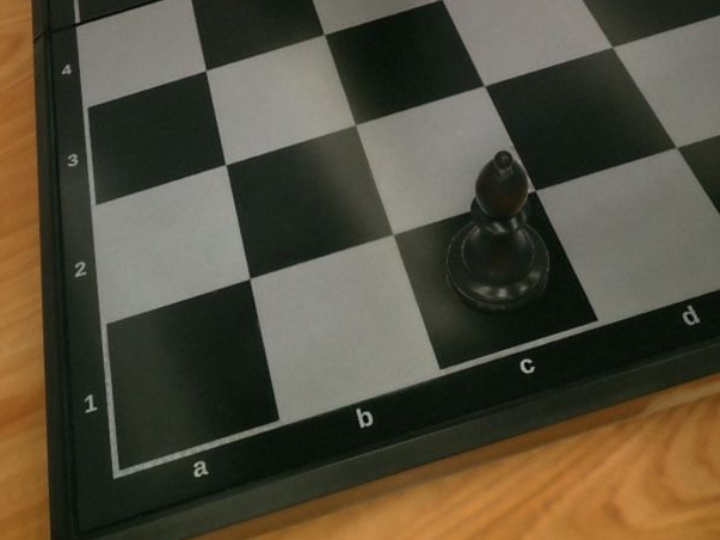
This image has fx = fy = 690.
What's the distance from my viewpoint to the black bishop @ (496,265), in meters? A rough figure will do.
About 0.13 m.
The spot at (512,418) is how far from the camera, in meters? A rough figure will do.
About 0.12 m.
Say the depth of the spot at (500,372). (in meters) A rough figure will do.
About 0.13 m.
So how far away from us is the spot at (102,229) in this picture, in meters? A rough figure will do.
About 0.16 m.
What's the distance from my viewpoint to the spot at (172,262), in meters? A rough figure will do.
About 0.15 m.
How far is the spot at (637,272) from where the picture was taken, in meters? A rough figure will do.
About 0.13 m.
